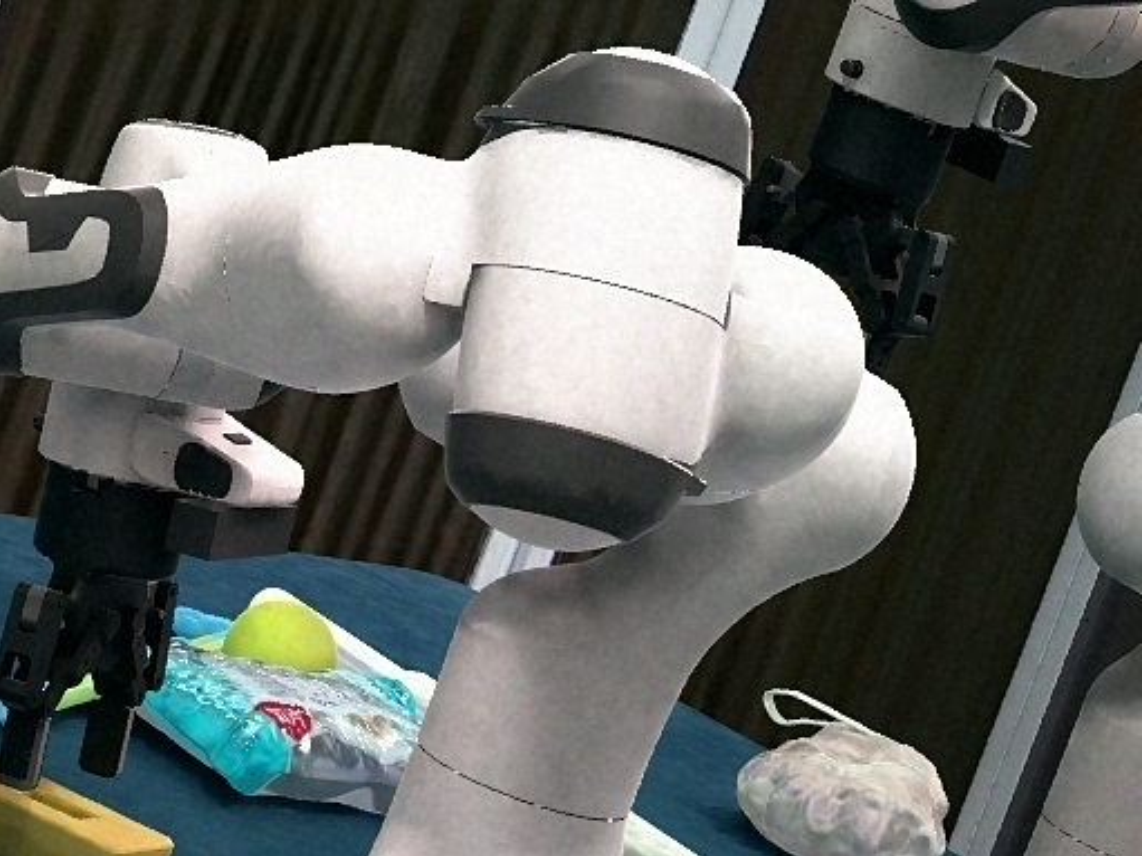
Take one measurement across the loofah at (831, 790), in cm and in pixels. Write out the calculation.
Actual span ≈ 12.5 cm
Opposite edges: (759, 755), (945, 846)
Span in the image = √((945 − 759)² + (846 − 755)²) = 207 px
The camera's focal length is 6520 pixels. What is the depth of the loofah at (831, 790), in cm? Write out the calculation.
Distance from the camera = focal length × actual span ÷ span in the image = 6520 × 12.5 ÷ 207 = 393.7 cm
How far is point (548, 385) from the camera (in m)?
2.778
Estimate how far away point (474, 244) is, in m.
2.821
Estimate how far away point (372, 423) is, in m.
4.365
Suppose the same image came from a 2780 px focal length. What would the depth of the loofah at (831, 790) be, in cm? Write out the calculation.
Distance from the camera = focal length × actual span ÷ span in the image = 2780 × 12.5 ÷ 207 = 167.9 cm
